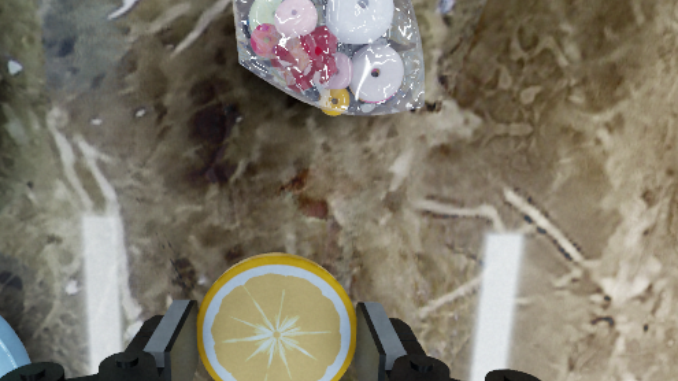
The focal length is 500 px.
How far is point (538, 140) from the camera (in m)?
0.19
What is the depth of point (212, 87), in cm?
18.3
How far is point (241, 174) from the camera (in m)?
0.19
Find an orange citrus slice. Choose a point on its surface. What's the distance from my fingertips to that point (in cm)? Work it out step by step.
Where the fingertips would meet: pixel (276, 335), depth ≈ 15.2 cm
Orange citrus slice: pixel (308, 322), depth ≈ 15.3 cm
Ahead = object depth - fingertip depth = 15.3 - 15.2 = 0.1 cm
Right of the fingertips ≈ 1.0 cm
Down from the fingertips ≈ -0.4 cm
Straight-line distance = √(ahead² + right² + down²) = √(0.1² + 1.0² + (-0.4)²) = 1.1 cm
